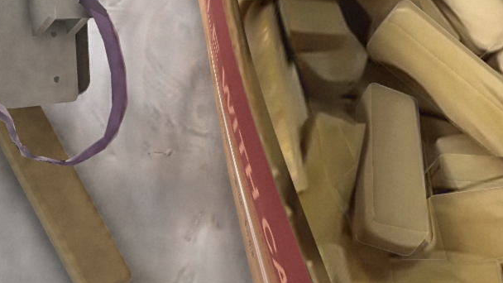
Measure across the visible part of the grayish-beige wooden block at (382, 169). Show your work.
Actual size ≈ 3.6 cm
Edge pixels: (355, 169), (423, 169)
Size in the image = 423 − 355 = 68 px
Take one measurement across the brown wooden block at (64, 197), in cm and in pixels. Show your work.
Actual size ≈ 3.1 cm
Edge pixels: (35, 213), (84, 187)
Size in the image = √((84 − 35)² + (213 − 187)²) = 55 px
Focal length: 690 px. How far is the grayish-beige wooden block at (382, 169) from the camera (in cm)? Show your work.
Depth = focal length × actual size ÷ size in the image = 690 × 3.6 ÷ 68 = 36.5 cm
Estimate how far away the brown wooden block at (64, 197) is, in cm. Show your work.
Depth = focal length × actual size ÷ size in the image = 690 × 3.1 ÷ 55 = 38.9 cm
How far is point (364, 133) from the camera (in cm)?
38.5
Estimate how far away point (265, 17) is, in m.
0.396
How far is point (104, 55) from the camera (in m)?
0.432
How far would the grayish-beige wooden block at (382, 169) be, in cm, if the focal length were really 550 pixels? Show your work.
Depth = focal length × actual size ÷ size in the image = 550 × 3.6 ÷ 68 = 29.1 cm
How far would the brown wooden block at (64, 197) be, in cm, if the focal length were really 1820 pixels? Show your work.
Depth = focal length × actual size ÷ size in the image = 1820 × 3.1 ÷ 55 = 102.6 cm
